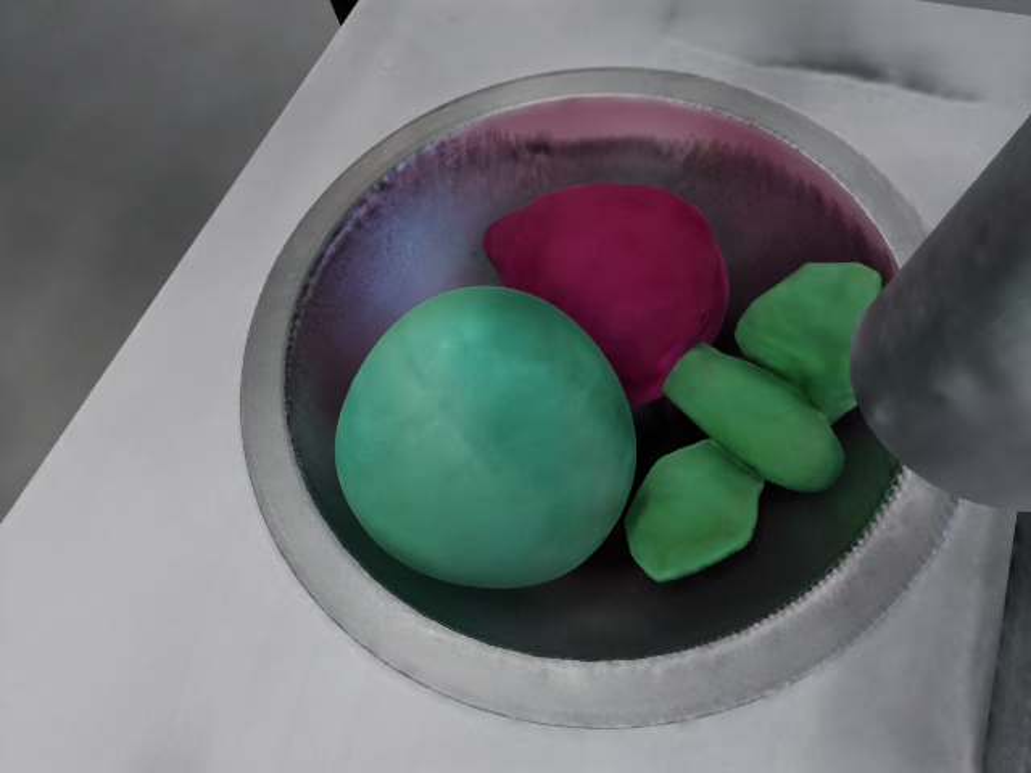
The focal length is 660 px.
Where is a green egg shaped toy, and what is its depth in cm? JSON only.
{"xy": [500, 380], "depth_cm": 12.1}
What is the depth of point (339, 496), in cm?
15.3
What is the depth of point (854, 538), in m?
0.127
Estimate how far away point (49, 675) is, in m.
0.137
